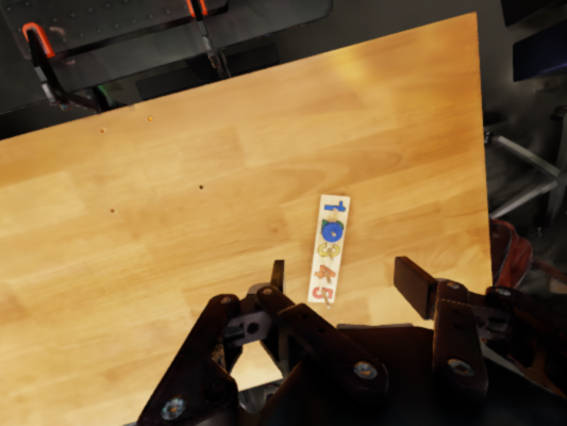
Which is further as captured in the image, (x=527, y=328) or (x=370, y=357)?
(x=527, y=328)

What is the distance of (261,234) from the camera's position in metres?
0.437

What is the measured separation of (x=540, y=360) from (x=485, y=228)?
490 millimetres

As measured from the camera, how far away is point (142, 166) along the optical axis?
0.399 metres

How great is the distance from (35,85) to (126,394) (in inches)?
23.33

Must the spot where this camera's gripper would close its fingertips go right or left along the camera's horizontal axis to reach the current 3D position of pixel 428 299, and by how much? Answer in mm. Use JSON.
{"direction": "right", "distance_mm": 36}

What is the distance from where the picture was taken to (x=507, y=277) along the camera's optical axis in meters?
1.242

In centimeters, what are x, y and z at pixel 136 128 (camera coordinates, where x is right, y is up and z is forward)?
(-23.8, 13.7, 38.5)

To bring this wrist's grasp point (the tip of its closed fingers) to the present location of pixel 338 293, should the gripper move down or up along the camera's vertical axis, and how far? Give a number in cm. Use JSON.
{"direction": "down", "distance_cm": 12.6}

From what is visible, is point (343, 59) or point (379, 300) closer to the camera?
point (343, 59)

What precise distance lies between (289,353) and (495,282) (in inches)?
63.48

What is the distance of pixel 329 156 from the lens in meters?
0.411

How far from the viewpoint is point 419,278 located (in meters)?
0.123

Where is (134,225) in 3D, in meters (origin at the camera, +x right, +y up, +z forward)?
(-0.263, -0.022, 0.420)

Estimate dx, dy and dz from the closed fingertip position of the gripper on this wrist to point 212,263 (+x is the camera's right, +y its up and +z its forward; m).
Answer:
(-0.172, -0.057, 0.280)

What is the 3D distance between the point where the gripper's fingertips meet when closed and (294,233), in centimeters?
27.6

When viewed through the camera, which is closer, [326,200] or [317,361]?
[317,361]

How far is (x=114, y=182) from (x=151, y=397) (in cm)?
43.4

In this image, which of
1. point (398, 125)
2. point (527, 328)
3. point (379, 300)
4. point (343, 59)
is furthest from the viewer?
point (379, 300)

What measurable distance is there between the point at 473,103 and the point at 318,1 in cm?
31.5

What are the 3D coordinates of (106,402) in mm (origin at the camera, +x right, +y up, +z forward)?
(-372, -398, 502)

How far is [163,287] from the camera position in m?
0.450

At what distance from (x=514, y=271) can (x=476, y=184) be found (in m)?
1.250

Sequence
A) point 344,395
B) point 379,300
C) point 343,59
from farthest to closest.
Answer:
point 379,300, point 343,59, point 344,395

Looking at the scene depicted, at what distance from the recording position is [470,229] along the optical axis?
45.8cm

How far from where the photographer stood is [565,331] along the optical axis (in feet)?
0.253

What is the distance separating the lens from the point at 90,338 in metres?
0.466
